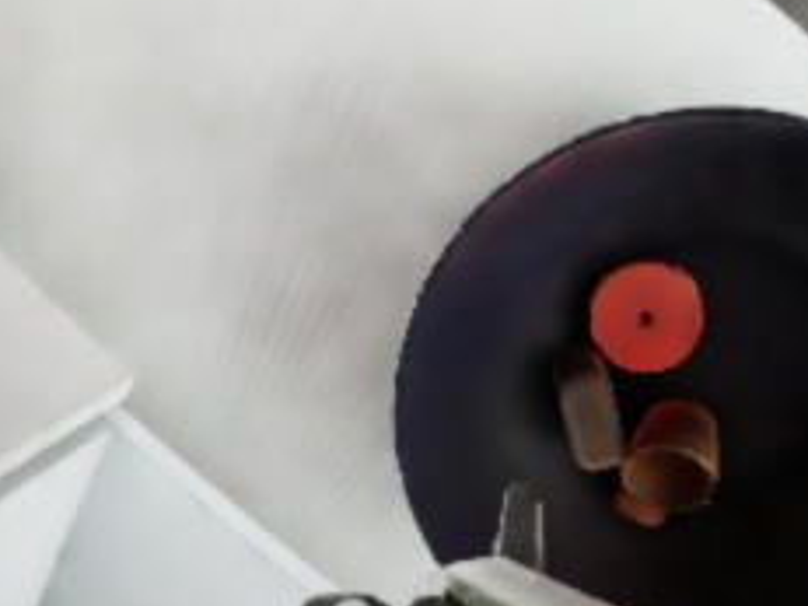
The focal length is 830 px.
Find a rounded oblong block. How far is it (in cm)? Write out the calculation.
Pixel: (585, 432)
Edges: (574, 350), (604, 468)
Span in the image = sqrt((604 - 574)**2 + (468 - 350)**2) = 122 px
Actual span ~ 3.7 cm
Depth = focal length * actual span / span in the image = 830 * 3.7 / 122 = 25.2 cm
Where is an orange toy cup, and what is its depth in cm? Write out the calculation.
Pixel: (659, 460)
Edges: (666, 403), (666, 517)
Span in the image = 517 - 403 = 114 px
Actual span ~ 3.7 cm
Depth = focal length * actual span / span in the image = 830 * 3.7 / 114 = 26.9 cm
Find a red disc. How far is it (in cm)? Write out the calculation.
Pixel: (641, 281)
Edges: (587, 313), (703, 313)
Span in the image = 703 - 587 = 116 px
Actual span ~ 3.5 cm
Depth = focal length * actual span / span in the image = 830 * 3.5 / 116 = 25.0 cm
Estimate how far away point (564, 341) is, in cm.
26.9
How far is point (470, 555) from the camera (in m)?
0.24
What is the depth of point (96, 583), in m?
0.25
